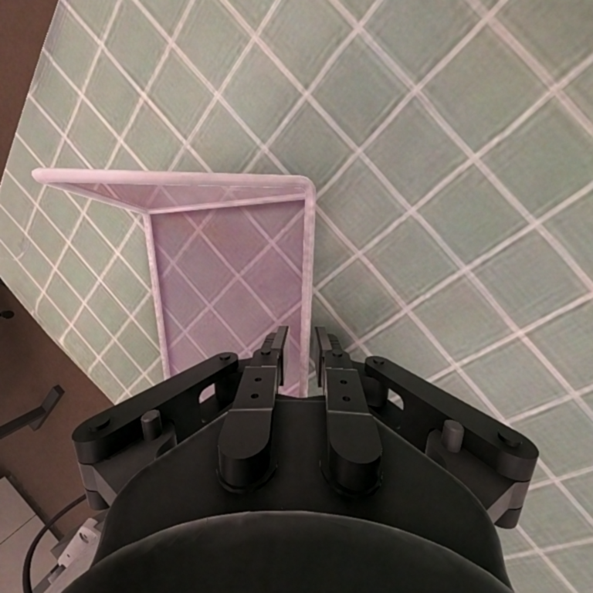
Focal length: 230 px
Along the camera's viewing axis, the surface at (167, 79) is 6.3 in out.
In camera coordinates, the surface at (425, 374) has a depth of 6.1 in.
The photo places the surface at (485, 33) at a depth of 4.4 in.
